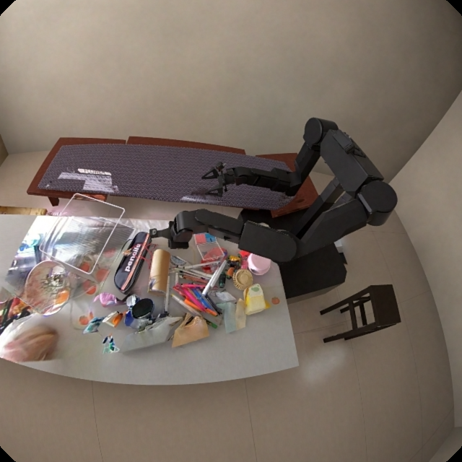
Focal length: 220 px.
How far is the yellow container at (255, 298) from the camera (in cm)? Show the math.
Physical size ~ 10.0 cm
Edge pixels: (250, 285), (256, 312)
Size in pixels = sqrt((256 - 250)**2 + (312 - 285)**2) = 28 px
Distance = focal length * physical size / size in pixels = 220 * 10.0 / 28 = 78.6 cm
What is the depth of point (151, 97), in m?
1.344
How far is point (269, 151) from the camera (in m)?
1.946
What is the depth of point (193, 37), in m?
1.010
